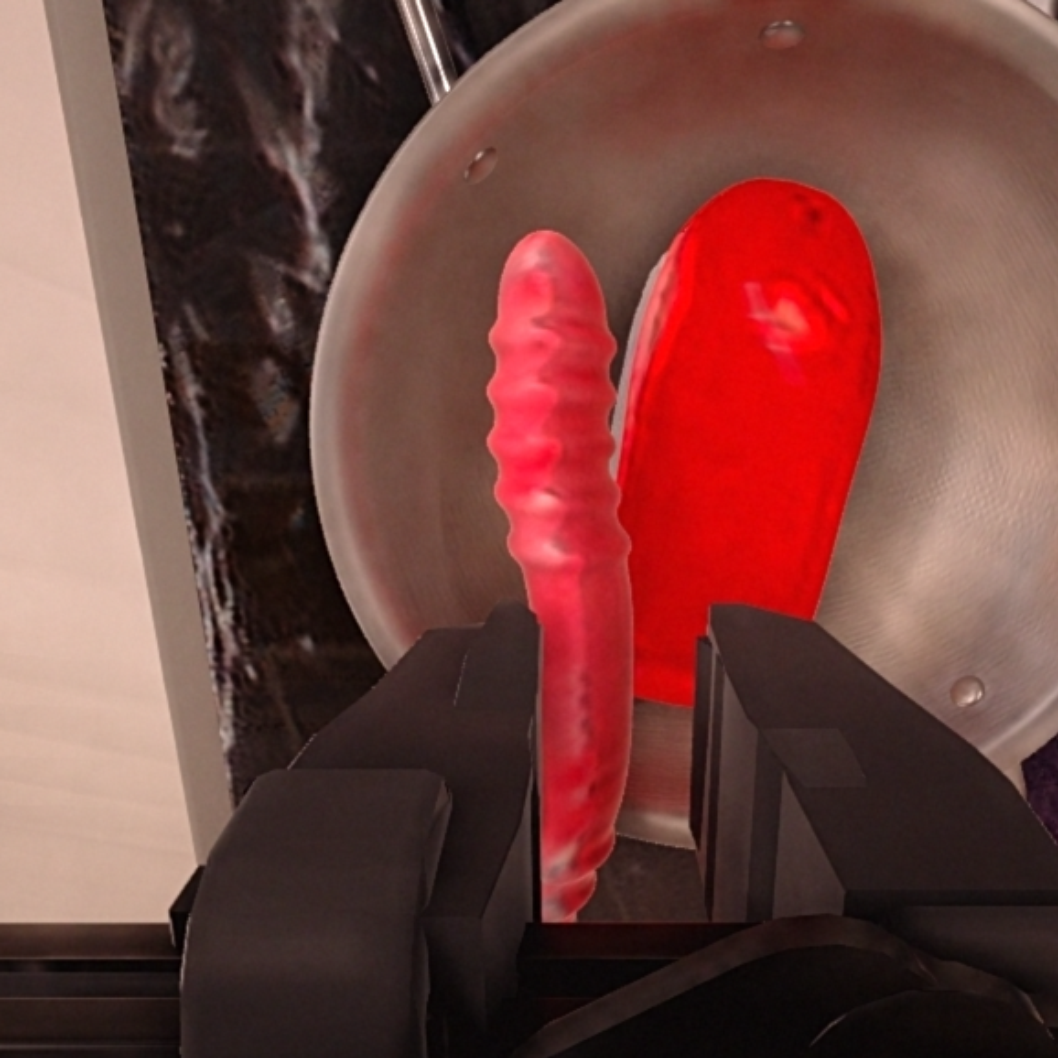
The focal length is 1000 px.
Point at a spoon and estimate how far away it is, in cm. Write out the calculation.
Location: (586, 720)
Endpoints: (539, 230), (589, 898)
Size in the image = sqrt((589 - 539)^2 + (898 - 230)^2) = 670 px
Physical size ≈ 7.3 cm
Distance = focal length * physical size / size in the image = 1000 * 7.3 / 670 = 10.9 cm
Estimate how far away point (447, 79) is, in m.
0.095
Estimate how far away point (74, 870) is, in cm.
16.8
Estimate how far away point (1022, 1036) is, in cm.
4.2
